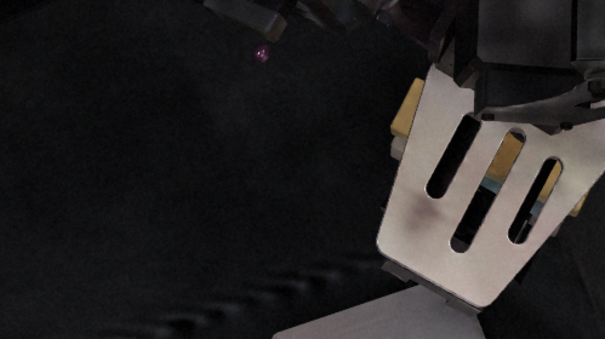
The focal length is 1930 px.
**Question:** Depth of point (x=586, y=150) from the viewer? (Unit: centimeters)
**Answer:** about 61.8 centimetres

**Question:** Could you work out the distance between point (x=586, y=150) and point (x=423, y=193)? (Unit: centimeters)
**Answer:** about 5.5 centimetres

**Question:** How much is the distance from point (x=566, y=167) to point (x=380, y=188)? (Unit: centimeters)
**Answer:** about 14.1 centimetres

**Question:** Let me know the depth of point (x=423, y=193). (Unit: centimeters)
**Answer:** about 61.2 centimetres

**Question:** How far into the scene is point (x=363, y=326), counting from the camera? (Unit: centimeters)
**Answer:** about 69.6 centimetres

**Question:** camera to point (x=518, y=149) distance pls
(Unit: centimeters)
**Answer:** about 71.2 centimetres

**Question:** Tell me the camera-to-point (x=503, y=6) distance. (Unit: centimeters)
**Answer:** about 54.0 centimetres

